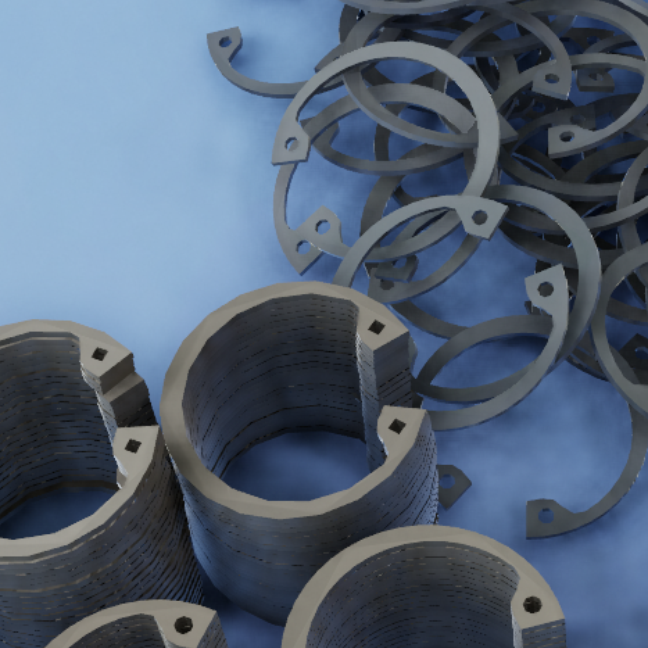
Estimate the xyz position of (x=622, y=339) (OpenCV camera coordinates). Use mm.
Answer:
(45, 2, 357)

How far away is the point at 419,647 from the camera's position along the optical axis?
31.6 cm

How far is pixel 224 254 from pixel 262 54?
0.136 feet

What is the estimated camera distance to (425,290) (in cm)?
34.5

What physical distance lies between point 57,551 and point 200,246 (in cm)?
8.3

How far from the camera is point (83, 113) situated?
374 mm

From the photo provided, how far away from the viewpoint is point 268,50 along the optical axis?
1.261 feet

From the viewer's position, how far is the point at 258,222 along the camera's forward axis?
364 mm

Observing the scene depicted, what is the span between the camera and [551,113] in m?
0.367

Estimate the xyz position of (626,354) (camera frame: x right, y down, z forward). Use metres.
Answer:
(0.045, 0.005, 0.352)

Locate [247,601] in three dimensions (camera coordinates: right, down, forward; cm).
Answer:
(-1.0, 3.8, 32.1)

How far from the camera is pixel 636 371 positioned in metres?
0.346

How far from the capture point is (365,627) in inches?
12.02

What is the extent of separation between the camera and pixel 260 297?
31.2 cm

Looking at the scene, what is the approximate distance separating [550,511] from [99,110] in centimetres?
9.9
